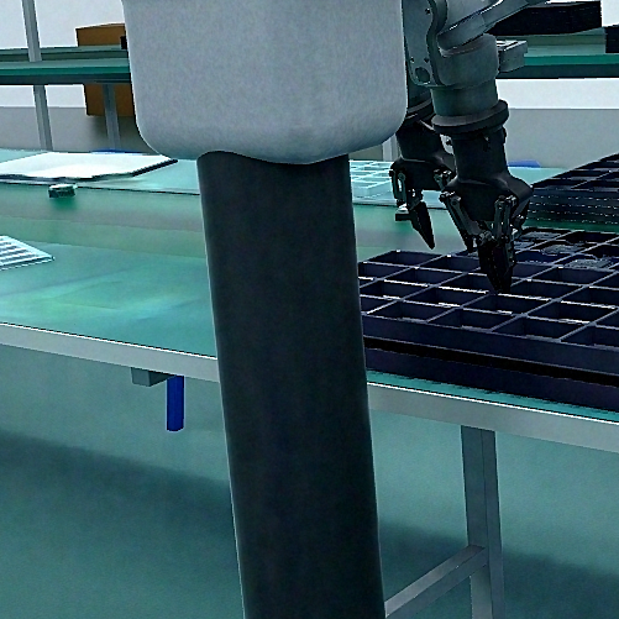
Question: Depth check: is pixel (9,227) in front of the white board at (98,168) from the camera's point of view? Yes or no?
Answer: yes

Question: Give me the direct distance from the white board at (98,168) to pixel (531,609). Round it. Tell me briefly.
Answer: The white board at (98,168) and pixel (531,609) sit about 119 centimeters from each other.

Question: does pixel (455,497) sit further than 420 centimeters away from the lens
Yes or no?
Answer: no

Question: What's the distance from my viewpoint to pixel (472,513)? Round it. Tell me briefly.
Answer: Along the camera's viewing axis, pixel (472,513) is 227 centimeters out.

Question: please estimate depth for pixel (412,434)
Round it. Tell me briefly.
Answer: Measured from the camera, pixel (412,434) is 340 centimeters away.

Question: How far away from the viewer does pixel (531,609) sit? Round it. Tell me briefly.
Answer: Pixel (531,609) sits 248 centimeters from the camera.

Question: Am I right that pixel (188,492) is closer to the camera than pixel (261,378), or not? Yes or no?
Answer: no

